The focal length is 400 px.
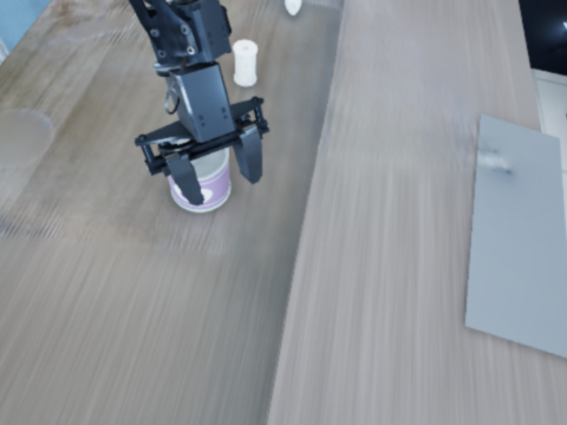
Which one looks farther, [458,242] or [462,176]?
[462,176]

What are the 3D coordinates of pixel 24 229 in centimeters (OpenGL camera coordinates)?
(-24.9, -1.7, -40.5)

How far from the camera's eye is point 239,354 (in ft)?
1.192

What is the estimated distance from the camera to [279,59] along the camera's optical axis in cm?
55.4

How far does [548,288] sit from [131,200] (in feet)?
1.265

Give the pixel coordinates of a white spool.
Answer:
[247, 70]

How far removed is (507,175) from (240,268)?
0.843 ft

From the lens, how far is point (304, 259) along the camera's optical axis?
274 mm

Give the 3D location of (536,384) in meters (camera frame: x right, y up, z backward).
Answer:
(0.161, -0.109, -0.246)

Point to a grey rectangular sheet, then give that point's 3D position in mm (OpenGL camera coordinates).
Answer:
(512, 263), at (167, -38, -283)

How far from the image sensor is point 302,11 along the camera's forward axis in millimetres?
610

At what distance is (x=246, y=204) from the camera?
43.8 cm

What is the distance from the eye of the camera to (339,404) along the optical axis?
0.232 metres

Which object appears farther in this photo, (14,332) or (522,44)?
(522,44)

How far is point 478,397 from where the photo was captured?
23.9cm

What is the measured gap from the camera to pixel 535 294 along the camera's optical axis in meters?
0.273

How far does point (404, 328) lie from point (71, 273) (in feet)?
1.002

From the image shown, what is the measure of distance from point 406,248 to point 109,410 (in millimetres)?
271

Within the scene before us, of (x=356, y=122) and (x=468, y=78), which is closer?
(x=356, y=122)
